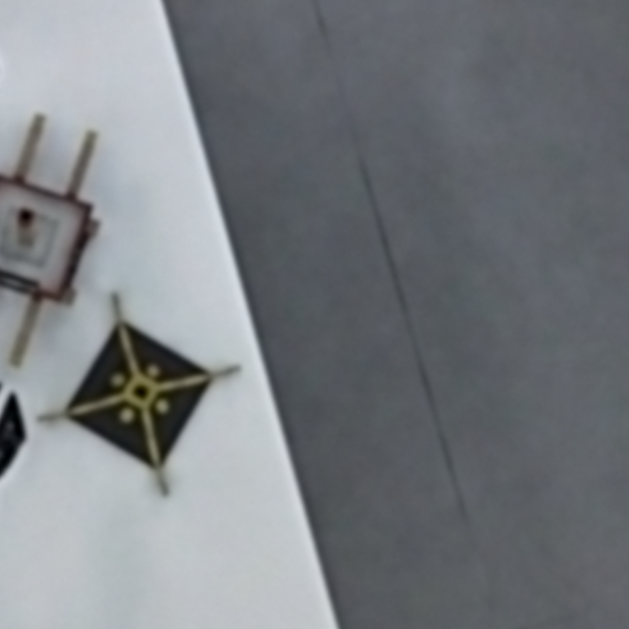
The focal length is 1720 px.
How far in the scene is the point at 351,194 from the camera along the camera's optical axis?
2860 mm

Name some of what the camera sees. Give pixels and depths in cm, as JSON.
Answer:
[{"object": "plinth", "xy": [44, 277], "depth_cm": 188.2}, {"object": "roof", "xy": [102, 409], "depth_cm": 193.8}]

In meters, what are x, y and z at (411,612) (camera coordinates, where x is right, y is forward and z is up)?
(0.152, 2.779, -0.472)

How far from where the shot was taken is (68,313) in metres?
1.963

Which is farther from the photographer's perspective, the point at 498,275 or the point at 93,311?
the point at 498,275

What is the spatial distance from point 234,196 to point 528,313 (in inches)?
20.62

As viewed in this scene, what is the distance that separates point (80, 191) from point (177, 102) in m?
0.158

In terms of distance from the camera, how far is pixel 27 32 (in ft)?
6.556

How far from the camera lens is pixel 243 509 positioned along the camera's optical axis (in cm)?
196.5

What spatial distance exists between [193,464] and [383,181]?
1022mm

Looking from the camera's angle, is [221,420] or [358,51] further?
[358,51]

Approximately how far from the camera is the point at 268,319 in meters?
2.808

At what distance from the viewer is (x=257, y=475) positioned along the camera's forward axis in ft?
6.469

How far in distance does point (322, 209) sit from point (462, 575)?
0.630 meters

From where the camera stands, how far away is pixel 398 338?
2839 millimetres

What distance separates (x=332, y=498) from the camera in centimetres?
278.4

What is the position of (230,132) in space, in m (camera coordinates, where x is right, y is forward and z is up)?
(-0.139, 2.842, 0.302)

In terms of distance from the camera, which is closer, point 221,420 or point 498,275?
point 221,420
